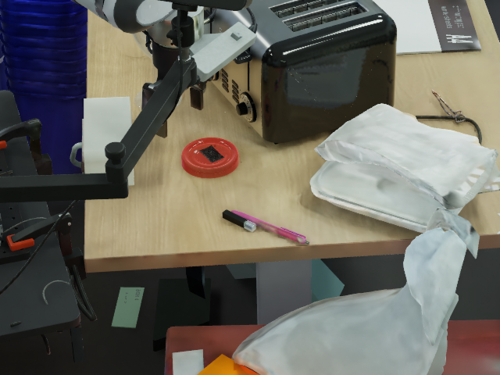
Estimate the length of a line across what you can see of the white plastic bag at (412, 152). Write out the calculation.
Physical span ~ 24.5 cm
Opposite edges: (343, 125), (485, 182)
Span in the image = sqrt((485 - 343)**2 + (182 - 125)**2) = 153 px
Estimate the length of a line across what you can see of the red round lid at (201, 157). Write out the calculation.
Physical span ~ 9.2 cm
Opposite edges: (181, 157), (238, 157)
Span in the image = 238 - 181 = 57 px
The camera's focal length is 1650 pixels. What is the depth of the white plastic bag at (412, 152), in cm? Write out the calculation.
Depth = focal length * physical span / span in the image = 1650 * 24.5 / 153 = 264.2 cm
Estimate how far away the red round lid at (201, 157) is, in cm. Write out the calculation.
Depth = focal length * physical span / span in the image = 1650 * 9.2 / 57 = 266.3 cm
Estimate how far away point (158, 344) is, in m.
3.384
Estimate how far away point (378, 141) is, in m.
2.512
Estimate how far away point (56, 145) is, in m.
3.712
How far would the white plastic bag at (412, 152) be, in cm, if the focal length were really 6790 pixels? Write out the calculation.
Depth = focal length * physical span / span in the image = 6790 * 24.5 / 153 = 1087.3 cm
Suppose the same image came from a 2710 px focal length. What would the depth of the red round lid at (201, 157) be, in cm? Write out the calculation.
Depth = focal length * physical span / span in the image = 2710 * 9.2 / 57 = 437.4 cm
